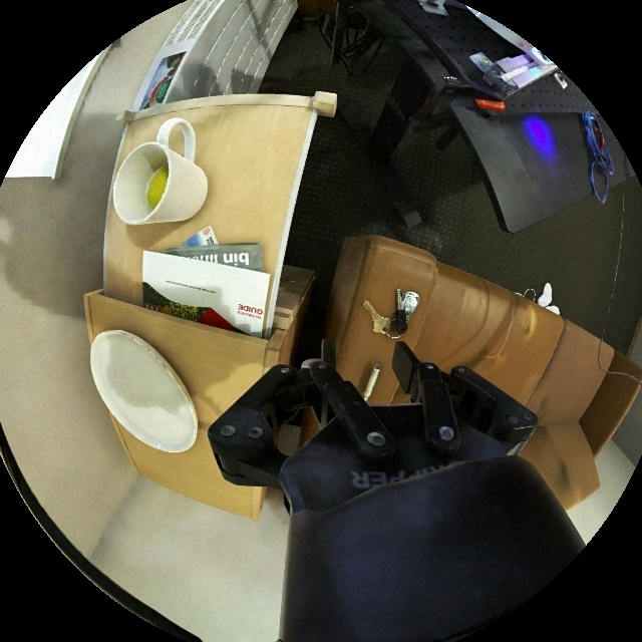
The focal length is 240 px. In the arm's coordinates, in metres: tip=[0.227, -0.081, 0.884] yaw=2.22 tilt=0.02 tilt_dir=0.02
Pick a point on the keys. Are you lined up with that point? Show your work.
Keys: at (405, 304)
Spot straight below the gripper: (334, 258)
Offset right in the picture ≈ 0.076 m
Offset up in the picture ≈ 0.000 m
Picture right, in the arm's axes = (cos(yaw), sin(yaw)) = (cos(2.22), sin(2.22)) = (-0.605, 0.797)
Picture up, in the arm's axes = (-sin(yaw), cos(yaw)) = (-0.797, -0.605)
Move = offset right × picture right + offset up × picture up = 0.076 × (-0.605, 0.797) + 0.000 × (-0.797, -0.605) = (-0.046, 0.061) m
Goal = tip + move = (0.227, -0.081) + (-0.046, 0.061) = (0.181, -0.020) m
Length of the move = √((-0.046)² + 0.061²) = 0.076 m
Lined up (within 0.02 m)? 0.076 ≥ 0.02, so no
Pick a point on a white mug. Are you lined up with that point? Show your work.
White mug: at (177, 205)
Spot straight below the gripper: (334, 258)
Offset right in the picture ≈ -0.193 m
Offset up in the picture ≈ 0.119 m
Picture right, in the arm's axes = (cos(yaw), sin(yaw)) = (cos(2.22), sin(2.22)) = (-0.605, 0.797)
Picture up, in the arm's axes = (-sin(yaw), cos(yaw)) = (-0.797, -0.605)
Move = offset right × picture right + offset up × picture up = -0.193 × (-0.605, 0.797) + 0.119 × (-0.797, -0.605) = (0.022, -0.226) m
Goal = tip + move = (0.227, -0.081) + (0.022, -0.226) = (0.249, -0.307) m
Length of the move = √(0.022² + (-0.226)²) = 0.227 m
Lined up (within 0.02 m)? 0.227 ≥ 0.02, so no
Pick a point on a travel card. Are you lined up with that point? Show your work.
Travel card: at (208, 239)
Spot straight below the gripper: (334, 258)
Offset right in the picture ≈ -0.189 m
Offset up in the picture ≈ 0.078 m
Picture right, in the arm's axes = (cos(yaw), sin(yaw)) = (cos(2.22), sin(2.22)) = (-0.605, 0.797)
Picture up, in the arm's axes = (-sin(yaw), cos(yaw)) = (-0.797, -0.605)
Move = offset right × picture right + offset up × picture up = -0.189 × (-0.605, 0.797) + 0.078 × (-0.797, -0.605) = (0.052, -0.198) m
Goal = tip + move = (0.227, -0.081) + (0.052, -0.198) = (0.279, -0.279) m
Length of the move = √(0.052² + (-0.198)²) = 0.205 m
Lined up (within 0.02 m)? 0.205 ≥ 0.02, so no
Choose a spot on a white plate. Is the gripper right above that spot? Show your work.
White plate: at (136, 395)
Spot straight below the gripper: (334, 258)
Offset right in the picture ≈ -0.368 m
Offset up in the picture ≈ -0.180 m
Picture right, in the arm's axes = (cos(yaw), sin(yaw)) = (cos(2.22), sin(2.22)) = (-0.605, 0.797)
Picture up, in the arm's axes = (-sin(yaw), cos(yaw)) = (-0.797, -0.605)
Move = offset right × picture right + offset up × picture up = -0.368 × (-0.605, 0.797) + (-0.180) × (-0.797, -0.605) = (0.366, -0.184) m
Goal = tip + move = (0.227, -0.081) + (0.366, -0.184) = (0.593, -0.265) m
Length of the move = √(0.366² + (-0.184)²) = 0.410 m
Lined up (within 0.02 m)? 0.410 ≥ 0.02, so no
